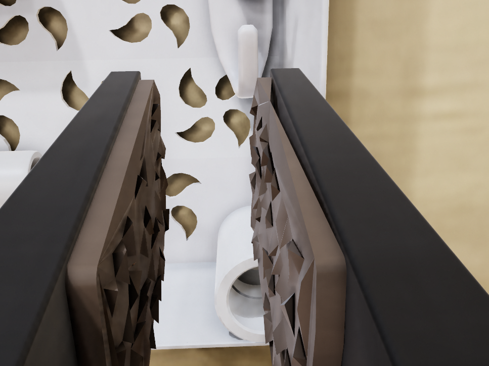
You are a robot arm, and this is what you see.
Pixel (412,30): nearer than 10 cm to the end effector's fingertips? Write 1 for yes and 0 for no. 1
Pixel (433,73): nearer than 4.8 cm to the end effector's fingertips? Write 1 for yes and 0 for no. 0
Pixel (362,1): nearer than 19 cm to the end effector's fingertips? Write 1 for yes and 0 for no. 1
